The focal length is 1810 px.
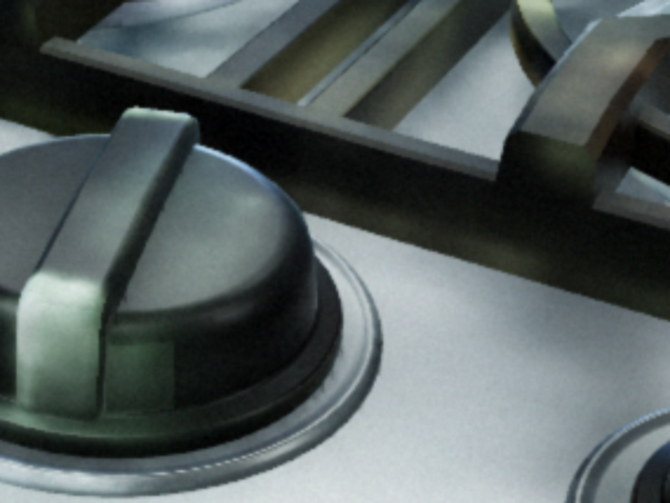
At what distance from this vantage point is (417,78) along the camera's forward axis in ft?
0.855

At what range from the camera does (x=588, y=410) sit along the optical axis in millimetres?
206

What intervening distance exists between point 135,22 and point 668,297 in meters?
0.102

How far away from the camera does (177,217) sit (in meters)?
0.205

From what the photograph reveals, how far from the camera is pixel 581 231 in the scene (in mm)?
223

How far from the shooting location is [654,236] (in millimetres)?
220

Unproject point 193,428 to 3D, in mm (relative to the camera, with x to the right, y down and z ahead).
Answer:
(-15, 19, 191)

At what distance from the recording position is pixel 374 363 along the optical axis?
208 mm

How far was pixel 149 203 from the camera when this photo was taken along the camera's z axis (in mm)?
201

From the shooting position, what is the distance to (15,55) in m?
0.248

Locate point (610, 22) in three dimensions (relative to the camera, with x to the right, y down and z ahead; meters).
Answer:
(0.036, -0.030, 0.243)

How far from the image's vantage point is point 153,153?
0.691 ft

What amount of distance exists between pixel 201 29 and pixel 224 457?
10.8 centimetres

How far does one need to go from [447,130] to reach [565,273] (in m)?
0.041

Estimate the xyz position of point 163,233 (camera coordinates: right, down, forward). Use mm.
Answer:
(-19, -2, 202)
